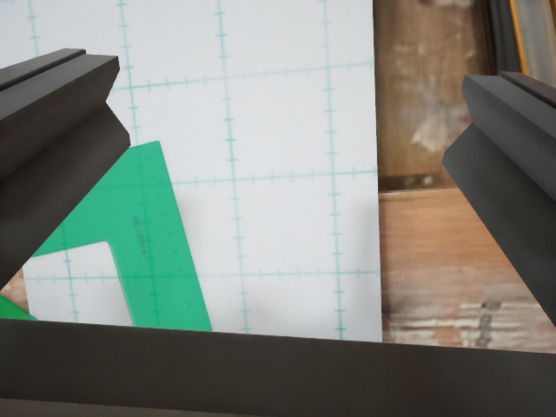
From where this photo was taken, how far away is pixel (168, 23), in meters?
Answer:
0.206 m
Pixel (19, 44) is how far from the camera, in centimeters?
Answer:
22.0 cm
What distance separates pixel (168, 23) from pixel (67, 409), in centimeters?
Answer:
21.5 cm
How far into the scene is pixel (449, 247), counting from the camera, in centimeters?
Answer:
20.6 cm
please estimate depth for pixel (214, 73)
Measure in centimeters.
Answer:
20.6 cm
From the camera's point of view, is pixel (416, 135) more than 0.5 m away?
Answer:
no
